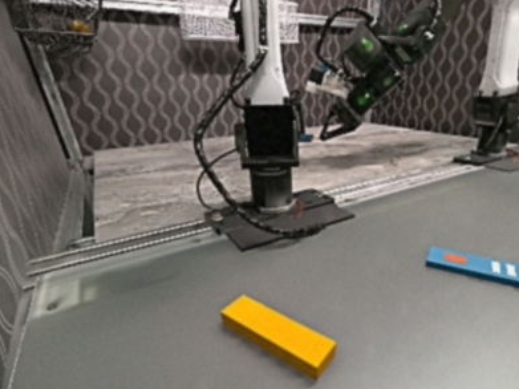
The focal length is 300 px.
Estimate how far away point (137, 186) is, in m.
0.607
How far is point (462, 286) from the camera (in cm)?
29.5
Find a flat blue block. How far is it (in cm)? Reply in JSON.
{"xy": [513, 274], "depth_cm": 29.6}
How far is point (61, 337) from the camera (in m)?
0.244
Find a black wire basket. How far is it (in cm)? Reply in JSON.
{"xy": [29, 31], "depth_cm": 53.3}
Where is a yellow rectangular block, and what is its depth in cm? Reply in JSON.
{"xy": [305, 359], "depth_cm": 20.3}
